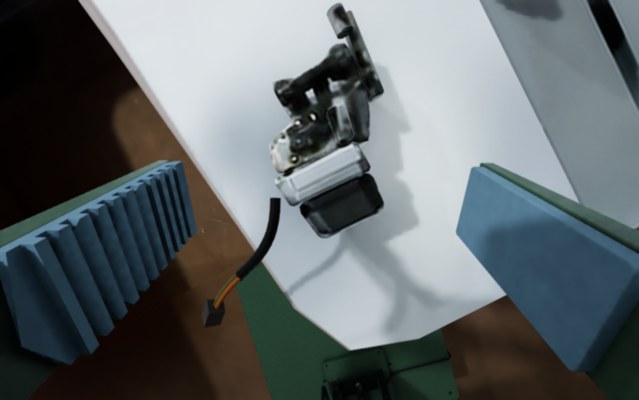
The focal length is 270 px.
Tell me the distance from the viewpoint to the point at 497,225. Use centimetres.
Along the camera's viewing axis, the point at 497,225 is 6.5 centimetres out.
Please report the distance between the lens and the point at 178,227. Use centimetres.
Looking through the camera, the point at 178,227 is about 8.0 centimetres away.
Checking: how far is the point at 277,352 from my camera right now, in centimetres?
The depth of the point at 277,352 is 75.0 centimetres.
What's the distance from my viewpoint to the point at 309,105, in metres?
The point at 309,105 lies at roughly 0.139 metres from the camera.
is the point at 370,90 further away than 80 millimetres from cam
yes
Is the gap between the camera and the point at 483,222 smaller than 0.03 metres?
no
